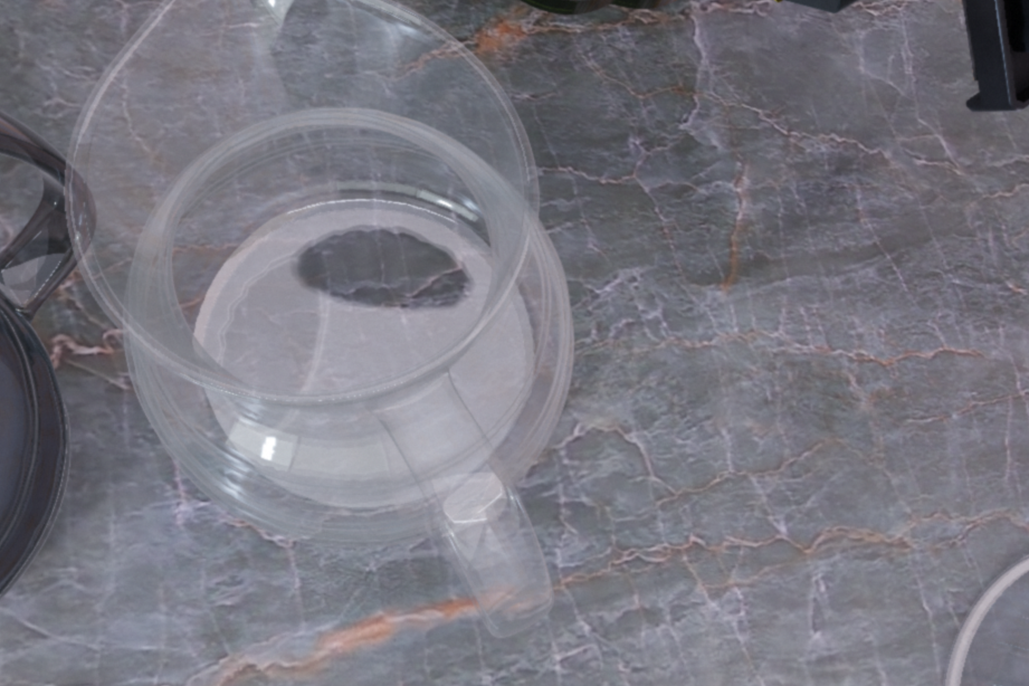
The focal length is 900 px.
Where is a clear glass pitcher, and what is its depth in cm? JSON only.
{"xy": [345, 336], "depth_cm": 24.1}
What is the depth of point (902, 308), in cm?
27.6
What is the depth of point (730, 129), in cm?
27.8
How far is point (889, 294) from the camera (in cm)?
27.6
